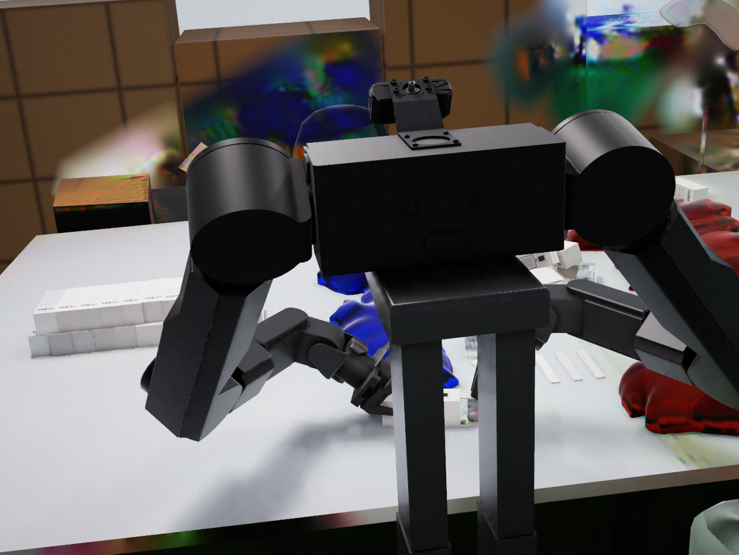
### How much distance separates the camera from the white box at x=155, y=304, in feet? Roughly is fine.
6

### Find the depth of point x=491, y=435. I need it in feet. Roughly is fine.
3

### Is point x=711, y=241 less than 10 ft out from the lens? Write 1 for yes and 0 for no.
1

